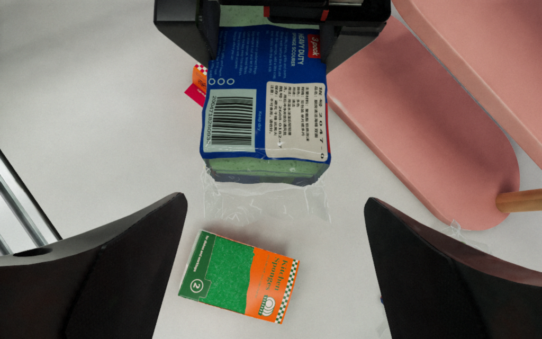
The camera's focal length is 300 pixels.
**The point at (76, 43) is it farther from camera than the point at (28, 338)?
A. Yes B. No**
A. Yes

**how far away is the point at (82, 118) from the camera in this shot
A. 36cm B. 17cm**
A. 36cm

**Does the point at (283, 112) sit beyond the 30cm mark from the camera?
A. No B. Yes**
A. No

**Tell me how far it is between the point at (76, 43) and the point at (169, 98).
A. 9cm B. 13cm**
B. 13cm

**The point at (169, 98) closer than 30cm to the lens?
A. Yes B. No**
B. No

